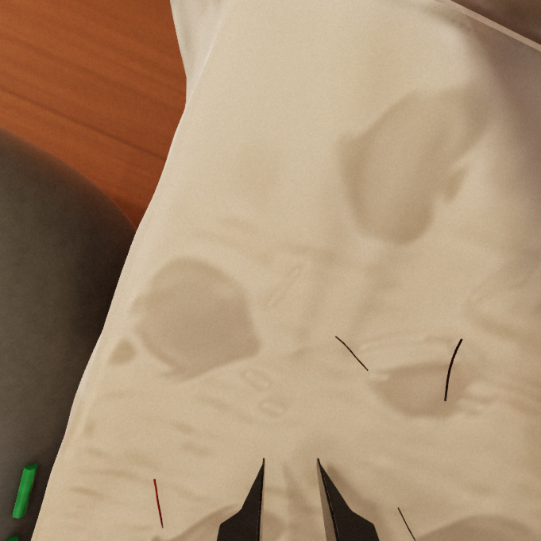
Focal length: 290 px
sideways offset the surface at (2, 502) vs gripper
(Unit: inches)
Around 8.1 in left.
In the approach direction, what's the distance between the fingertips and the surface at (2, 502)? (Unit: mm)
About 71 mm along the axis.
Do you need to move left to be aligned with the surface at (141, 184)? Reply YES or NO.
YES
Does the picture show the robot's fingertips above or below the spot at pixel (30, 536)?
In the picture, the robot's fingertips are above the spot at pixel (30, 536).
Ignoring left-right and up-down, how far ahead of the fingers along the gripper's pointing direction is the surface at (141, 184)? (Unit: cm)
Approximately 34.4 cm.
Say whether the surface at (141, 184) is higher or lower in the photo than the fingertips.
The surface at (141, 184) is higher in the photo.
